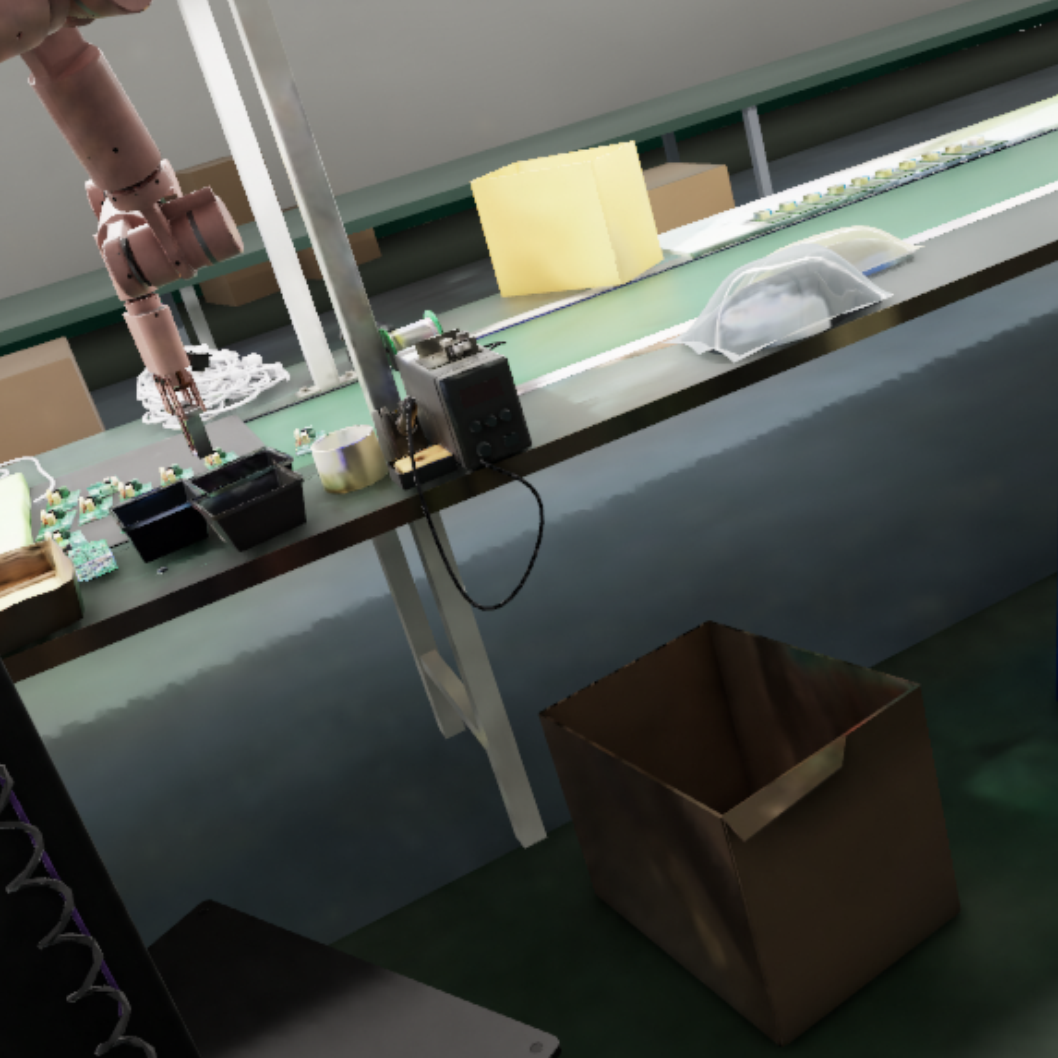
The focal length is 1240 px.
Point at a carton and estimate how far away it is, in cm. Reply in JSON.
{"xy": [793, 794], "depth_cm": 137.1}
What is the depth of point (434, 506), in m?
1.497
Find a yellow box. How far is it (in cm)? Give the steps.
Position in the image: (530, 209)
Edge pixels: (487, 243), (649, 203)
Size in pixels = sqrt((649 - 487)**2 + (243 - 203)**2) = 167 px
Actual size ~ 31.7 cm
Depth = focal length * actual size / size in pixels = 1240 * 31.7 / 167 = 235.4 cm
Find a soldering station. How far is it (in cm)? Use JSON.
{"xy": [455, 397], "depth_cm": 147.0}
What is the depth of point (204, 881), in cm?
208.6
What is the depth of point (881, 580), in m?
2.455
